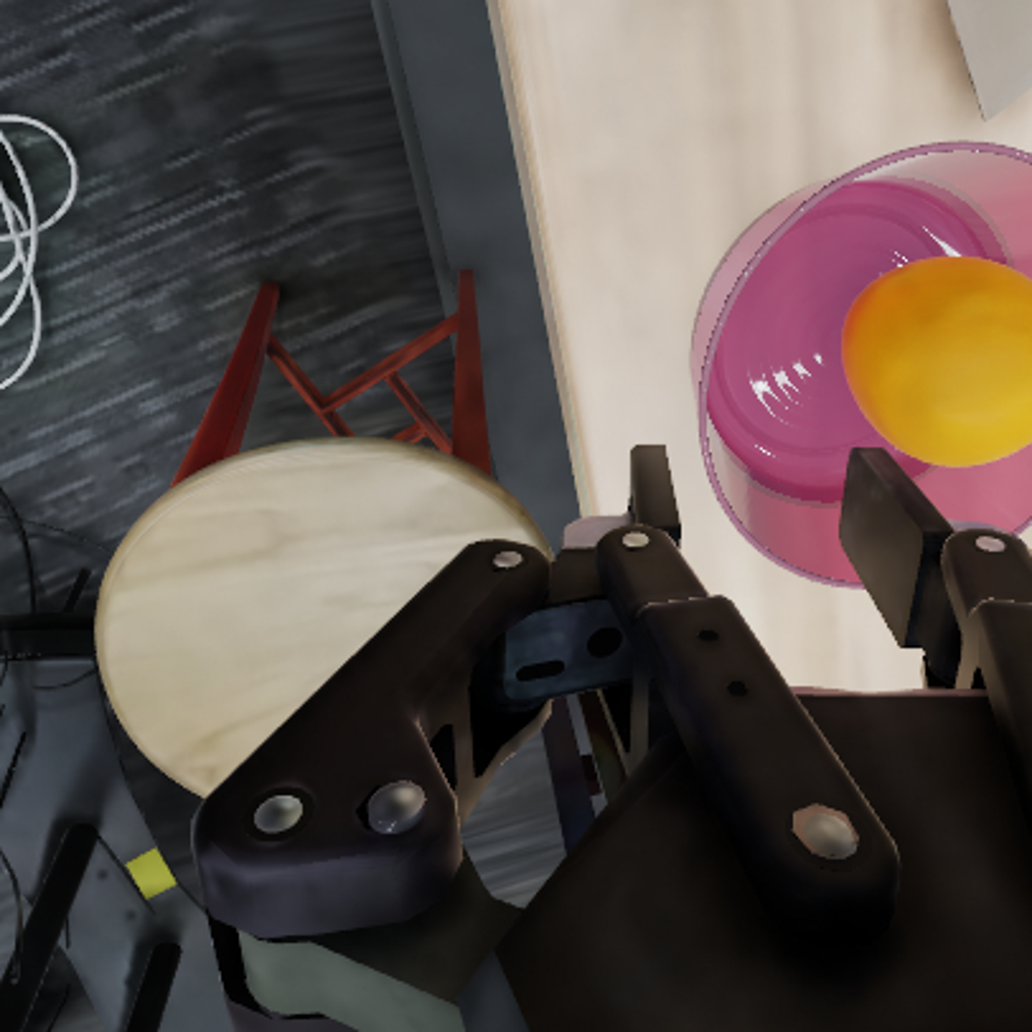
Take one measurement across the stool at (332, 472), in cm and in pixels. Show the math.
Real span: about 39.1 cm
Endpoints: (94, 634), (482, 371)
Span in the image = sqrt((482 - 94)^2 + (634 - 371)^2) = 469 px
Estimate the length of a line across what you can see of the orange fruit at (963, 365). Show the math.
Real span: about 5.6 cm
Endpoints: (921, 259), (1000, 457)
Span in the image = sqrt((1000 - 921)^2 + (457 - 259)^2) = 213 px
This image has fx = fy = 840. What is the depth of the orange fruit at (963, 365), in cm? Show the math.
Depth = focal length * real span / span in the image = 840 * 5.6 / 213 = 22.1 cm
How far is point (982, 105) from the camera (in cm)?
22.4
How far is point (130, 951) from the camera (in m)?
1.282
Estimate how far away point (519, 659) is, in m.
0.116
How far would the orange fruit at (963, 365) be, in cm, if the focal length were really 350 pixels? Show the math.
Depth = focal length * real span / span in the image = 350 * 5.6 / 213 = 9.2 cm
